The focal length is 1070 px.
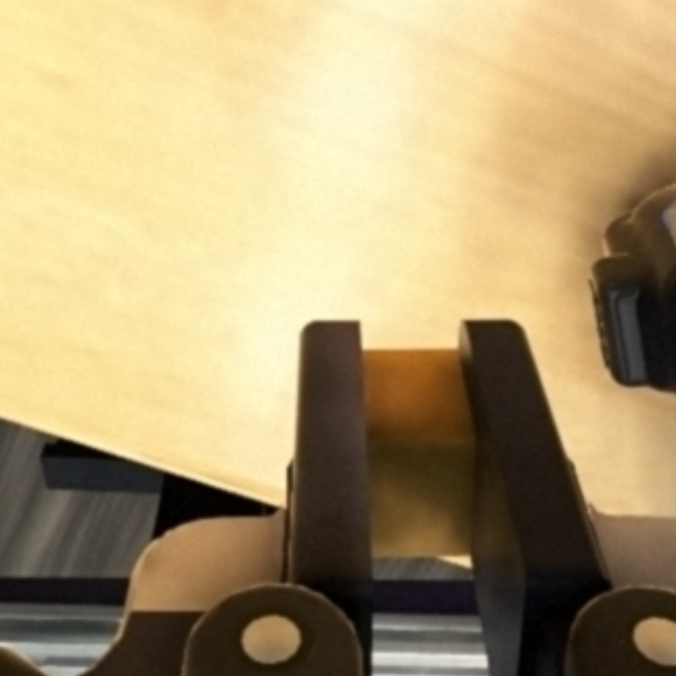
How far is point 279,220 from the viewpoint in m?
0.178

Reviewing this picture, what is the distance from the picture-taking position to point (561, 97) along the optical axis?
0.166 meters

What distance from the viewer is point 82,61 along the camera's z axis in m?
0.162

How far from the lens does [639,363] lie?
16.0cm

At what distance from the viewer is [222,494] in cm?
80.8

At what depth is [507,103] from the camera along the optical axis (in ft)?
0.546
